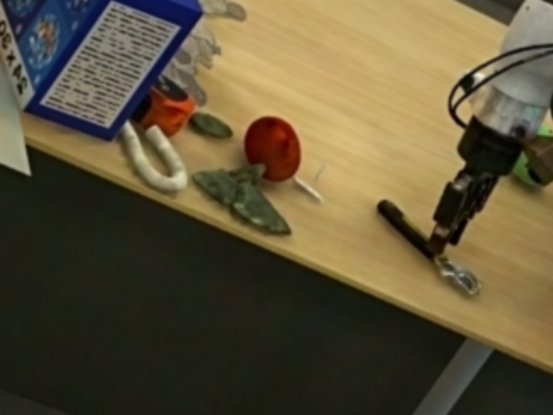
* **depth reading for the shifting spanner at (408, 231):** 3.92 metres
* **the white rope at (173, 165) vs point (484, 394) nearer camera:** the white rope at (173, 165)
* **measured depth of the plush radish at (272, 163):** 3.80 metres
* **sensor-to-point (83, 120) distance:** 3.64 metres
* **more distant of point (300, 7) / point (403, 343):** point (403, 343)
